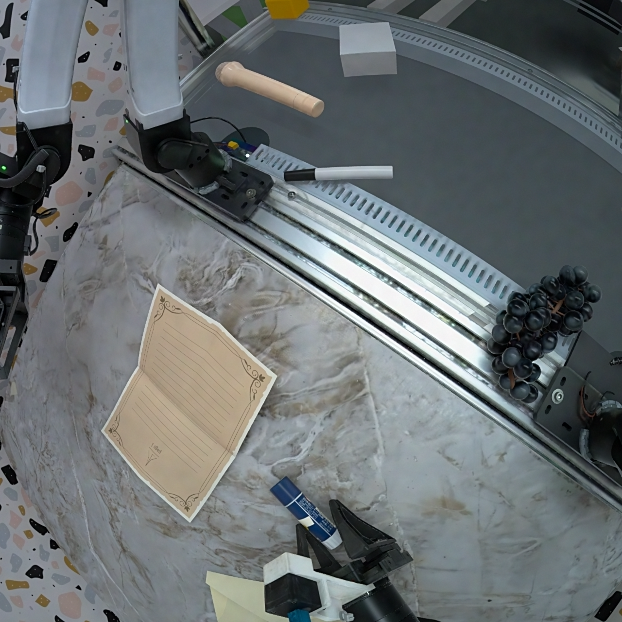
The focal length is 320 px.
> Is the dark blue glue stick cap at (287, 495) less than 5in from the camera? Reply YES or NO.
NO.
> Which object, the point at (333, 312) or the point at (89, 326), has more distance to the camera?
The point at (89, 326).
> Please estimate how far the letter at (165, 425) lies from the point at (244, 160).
15.3in.
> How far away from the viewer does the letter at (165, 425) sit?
14.3in.
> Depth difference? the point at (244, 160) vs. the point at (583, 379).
7.0in.
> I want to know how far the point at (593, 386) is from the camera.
10.3in.
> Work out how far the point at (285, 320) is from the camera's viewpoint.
14.4in.
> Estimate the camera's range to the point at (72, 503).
15.3in.
